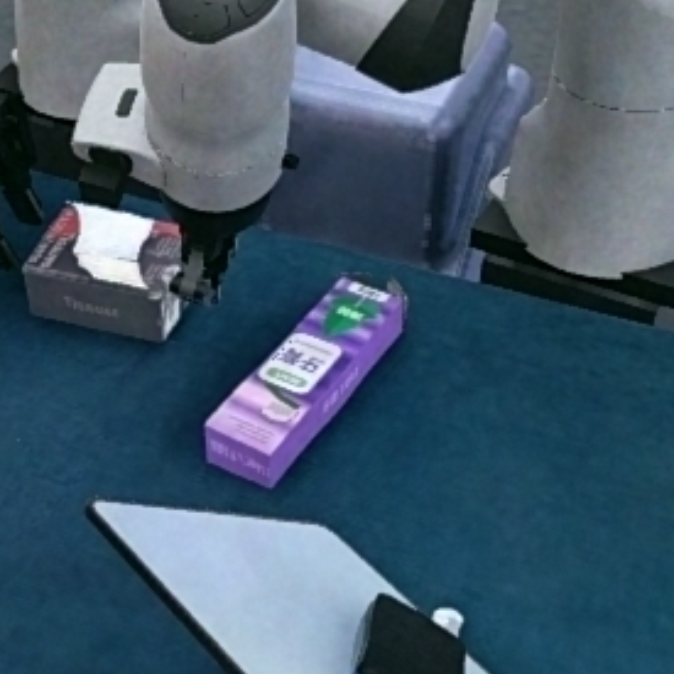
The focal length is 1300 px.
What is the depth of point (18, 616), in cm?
82.6
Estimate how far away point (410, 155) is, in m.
1.179
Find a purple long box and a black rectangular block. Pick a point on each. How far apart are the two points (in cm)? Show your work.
Purple long box: pixel (344, 332), depth ≈ 94.6 cm
Black rectangular block: pixel (412, 672), depth ≈ 62.4 cm
Offset across the image ≈ 17.0 cm
Depth offset = 94.6 − 62.4 = 32.2 cm
Total distance = √(offset across the image² + depth offset²) = √(17.0² + 32.2²) = 36.4 cm
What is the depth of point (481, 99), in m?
1.208
